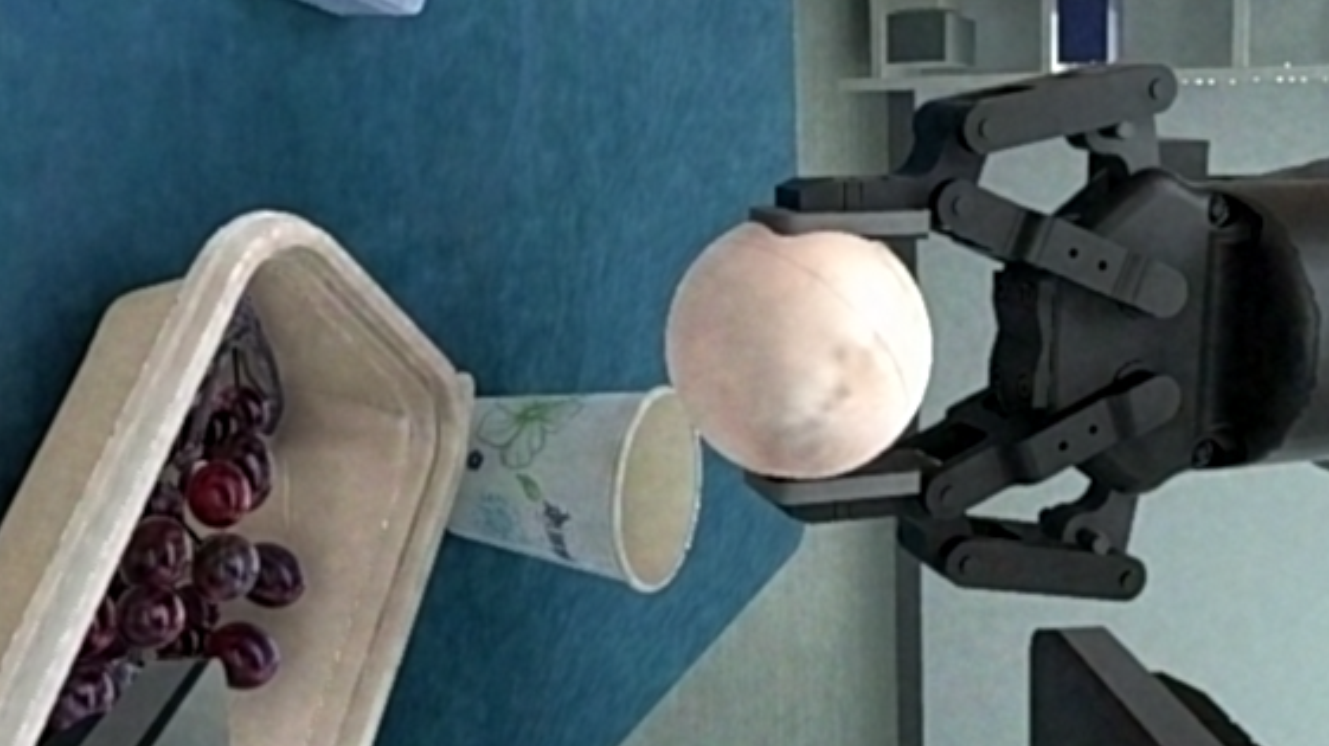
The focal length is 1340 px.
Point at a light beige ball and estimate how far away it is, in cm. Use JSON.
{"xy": [816, 328], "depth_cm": 28.7}
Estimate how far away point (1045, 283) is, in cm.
32.2
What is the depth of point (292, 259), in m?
0.345
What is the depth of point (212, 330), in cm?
31.1
